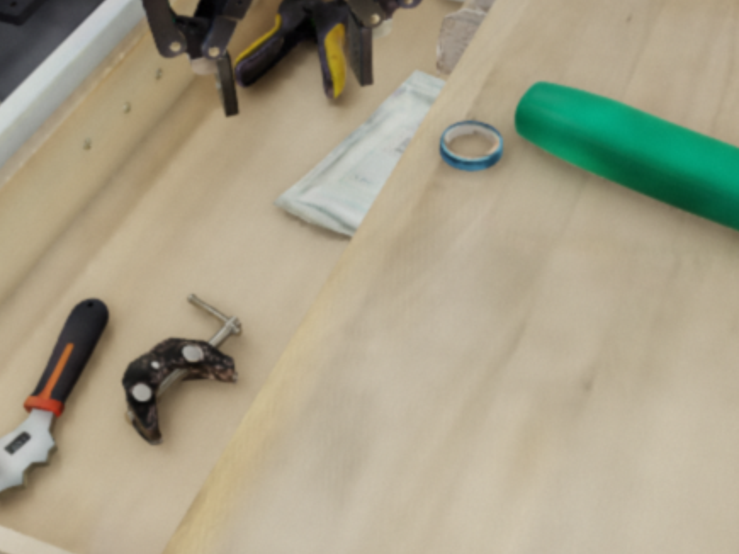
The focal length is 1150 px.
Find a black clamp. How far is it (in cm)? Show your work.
Position in the image: (153, 364)
Edges: (134, 429), (233, 316)
Size in the image = √((233 − 134)² + (429 − 316)²) = 150 px
True size ≈ 9.6 cm
Depth = focal length × true size / size in the image = 1150 × 9.6 / 150 = 73.6 cm
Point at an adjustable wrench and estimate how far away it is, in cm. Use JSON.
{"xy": [22, 442], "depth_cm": 70.2}
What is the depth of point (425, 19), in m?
1.020
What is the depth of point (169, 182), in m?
0.875
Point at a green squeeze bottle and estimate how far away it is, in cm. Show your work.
Position in the image: (585, 135)
Edges: (676, 206), (703, 134)
Size in the image = √((703 − 676)² + (206 − 134)²) = 77 px
True size ≈ 4.4 cm
Depth = focal length × true size / size in the image = 1150 × 4.4 / 77 = 65.7 cm
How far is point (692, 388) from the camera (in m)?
0.561
